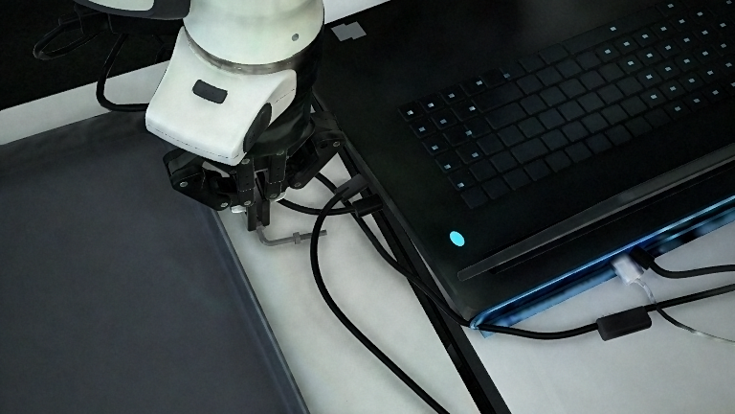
### If you measured straight from the hex key at pixel 259,230 to the surface at 216,209 with a ruler, what would you get (centimeters)? Answer in JSON.
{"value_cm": 5.6}

### How far is the cable at pixel 444,305 from me, looking through this camera (centimeters)? Answer in JSON.
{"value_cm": 99.6}

### Compute the depth of the hex key at pixel 259,230 in camera coordinates. Measure in centimeters. Answer in JSON.
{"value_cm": 103.9}

### Give the depth of the surface at 216,209 relative to the camera. Measure in centimeters. Answer in JSON.
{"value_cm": 99.3}

### does the camera sit more than 60 centimeters from the surface at 428,267
Answer in JSON.
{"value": true}

### Give me the range from the camera to the surface at 664,287. Measure in centimeters. Answer in JSON.
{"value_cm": 102.5}

### Give me the depth of the surface at 663,318. Measure in centimeters. Answer in JSON.
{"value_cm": 100.9}

### How far back from the lens is the surface at 664,129 (centimeters)? Answer in JSON.
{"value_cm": 107.4}

